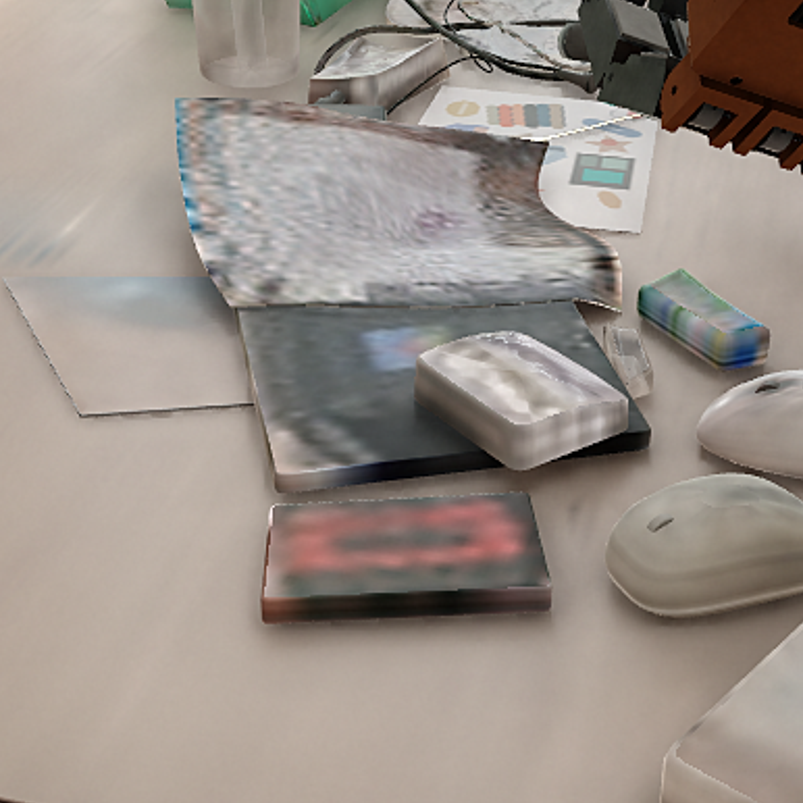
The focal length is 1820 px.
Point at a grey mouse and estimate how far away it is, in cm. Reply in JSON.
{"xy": [714, 566], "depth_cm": 77.8}
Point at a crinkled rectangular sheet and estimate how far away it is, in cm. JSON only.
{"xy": [342, 246], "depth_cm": 104.9}
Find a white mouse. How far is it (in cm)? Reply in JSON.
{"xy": [797, 439], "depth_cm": 88.0}
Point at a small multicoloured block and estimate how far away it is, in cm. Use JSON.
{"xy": [741, 333], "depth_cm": 97.7}
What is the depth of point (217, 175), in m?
1.085
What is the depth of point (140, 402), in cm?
92.3
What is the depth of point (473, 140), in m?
1.175
